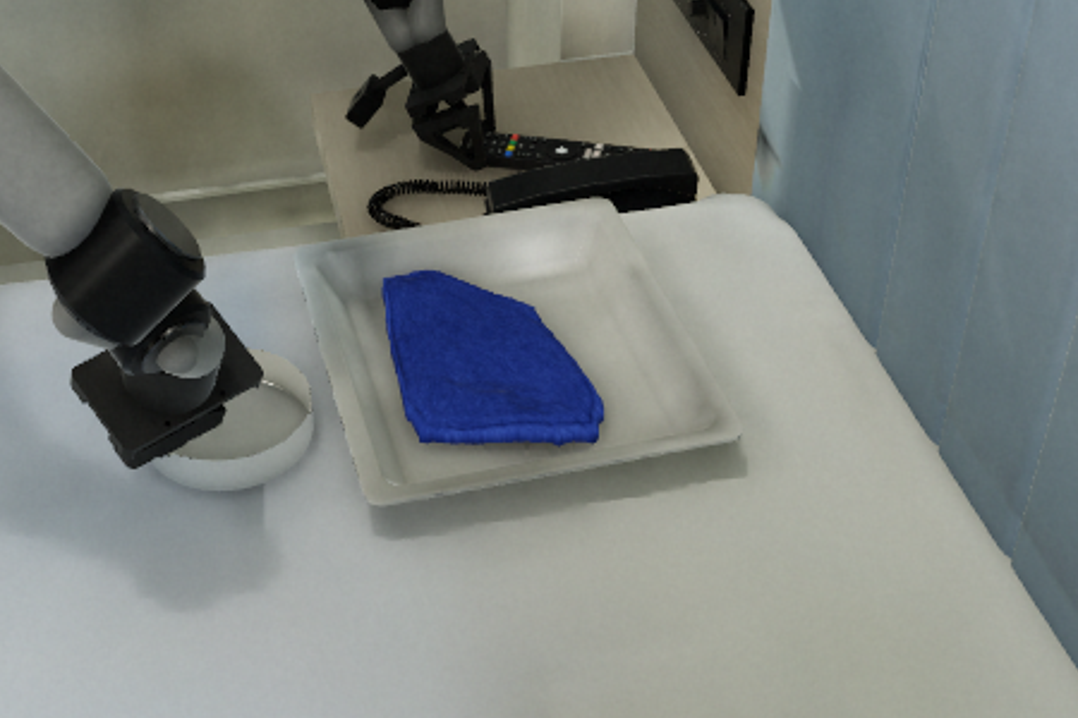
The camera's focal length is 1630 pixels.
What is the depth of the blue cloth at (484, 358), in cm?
110.7
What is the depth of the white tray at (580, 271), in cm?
112.0
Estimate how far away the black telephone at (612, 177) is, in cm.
153.7
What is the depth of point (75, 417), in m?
1.119
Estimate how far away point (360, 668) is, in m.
0.930
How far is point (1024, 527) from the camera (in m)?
0.943
